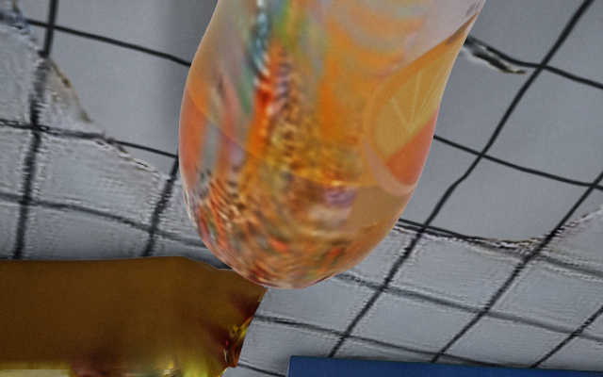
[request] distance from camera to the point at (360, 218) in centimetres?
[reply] 16.0 cm
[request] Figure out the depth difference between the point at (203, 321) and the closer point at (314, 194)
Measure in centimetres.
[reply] 8.3 cm
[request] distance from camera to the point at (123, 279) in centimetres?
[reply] 24.5 cm
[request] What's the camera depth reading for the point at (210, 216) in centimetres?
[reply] 16.9 cm
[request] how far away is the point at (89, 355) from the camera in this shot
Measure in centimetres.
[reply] 21.7 cm
